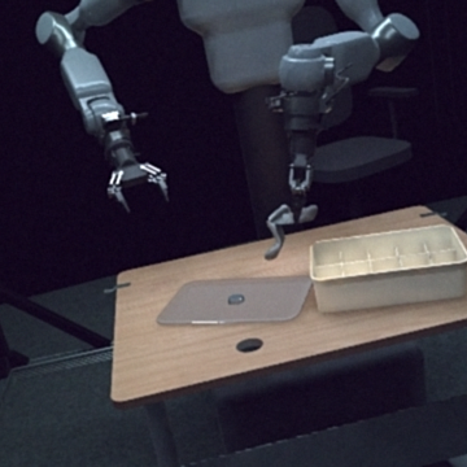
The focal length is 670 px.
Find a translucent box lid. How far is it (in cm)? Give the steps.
Location: (230, 292)
Edge pixels: (167, 304), (305, 297)
Apparent size = √((305 − 167)² + (304 − 297)²) = 138 px
True size ≈ 29.5 cm
Distance = focal length × true size ÷ apparent size = 670 × 29.5 ÷ 138 = 143.2 cm
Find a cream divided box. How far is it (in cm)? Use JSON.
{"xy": [353, 260], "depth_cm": 140.1}
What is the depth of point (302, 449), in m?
1.371
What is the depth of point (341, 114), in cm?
318.7
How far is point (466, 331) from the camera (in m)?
2.317
